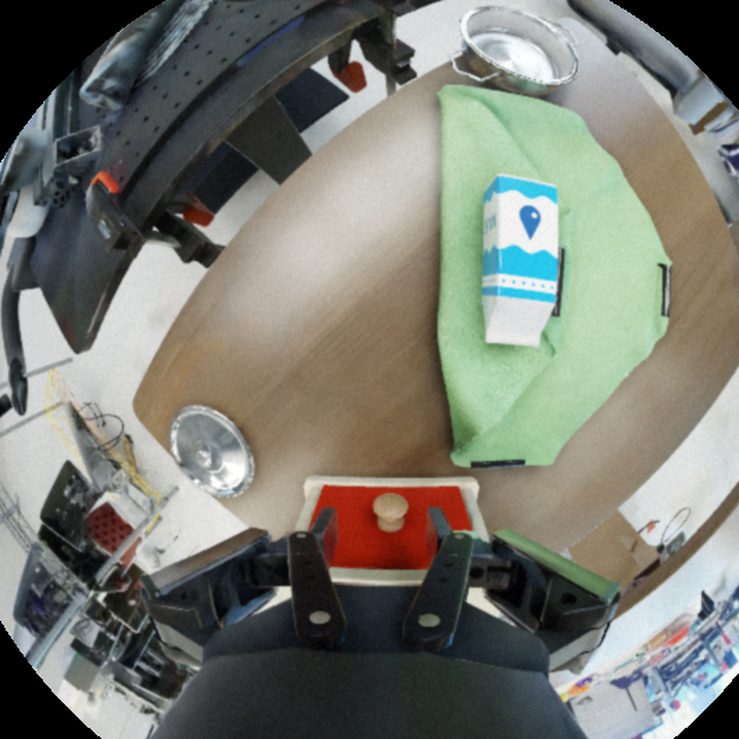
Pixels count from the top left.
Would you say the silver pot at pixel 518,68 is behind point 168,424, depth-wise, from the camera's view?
No.
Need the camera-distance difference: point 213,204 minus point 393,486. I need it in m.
Roughly 0.469 metres.
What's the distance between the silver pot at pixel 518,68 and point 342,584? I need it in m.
Roughly 0.353 metres.
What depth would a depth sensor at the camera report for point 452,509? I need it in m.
Roughly 0.205 metres.
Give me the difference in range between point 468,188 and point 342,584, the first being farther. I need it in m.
Roughly 0.102 metres.
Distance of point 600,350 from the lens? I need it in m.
Roughly 0.203 metres.
